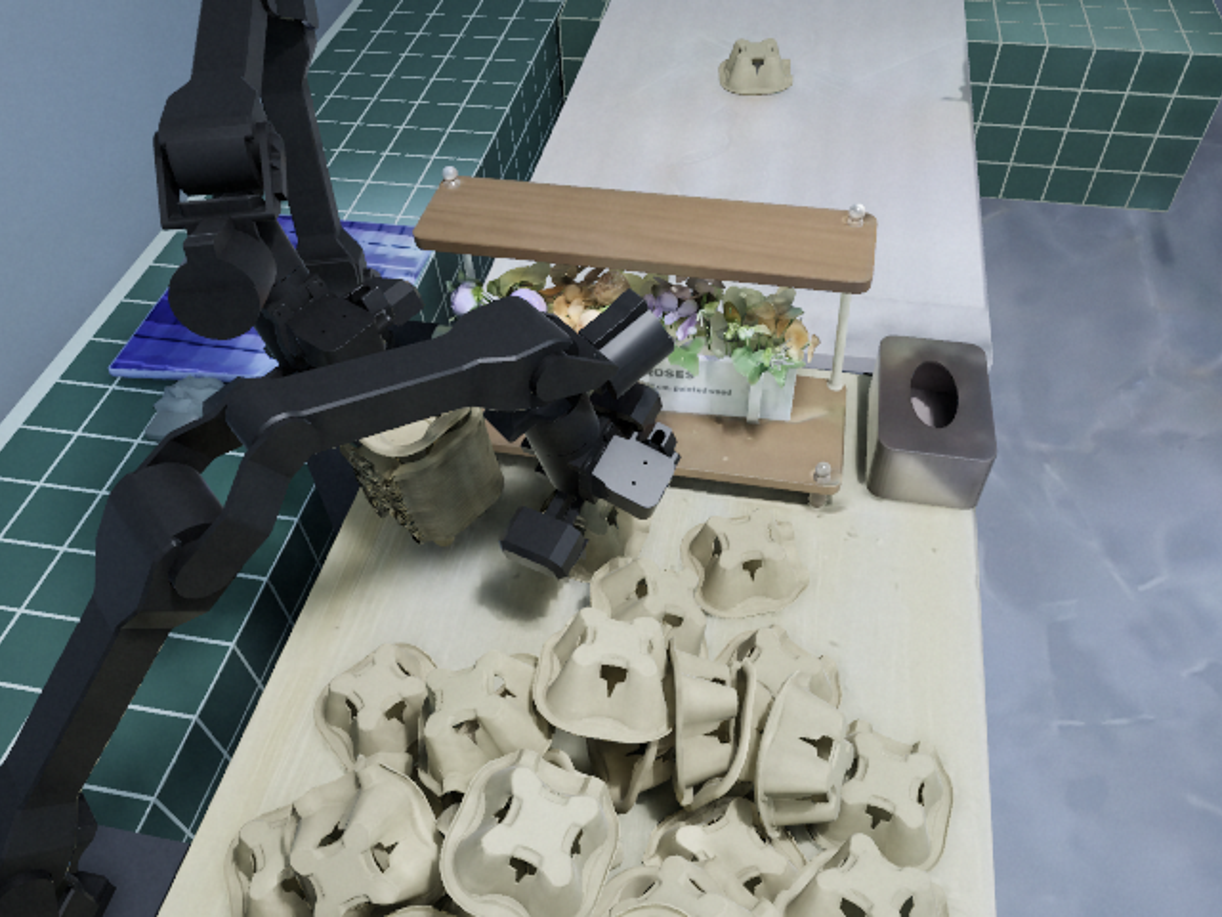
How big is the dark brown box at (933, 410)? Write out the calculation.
Actual span ~ 17.2 cm
Edges: (924, 504), (941, 340)
Apparent span = sqrt((941 - 924)**2 + (504 - 340)**2) = 165 px
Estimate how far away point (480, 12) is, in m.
2.368
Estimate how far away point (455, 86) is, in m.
2.136
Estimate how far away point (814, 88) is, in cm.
146.0
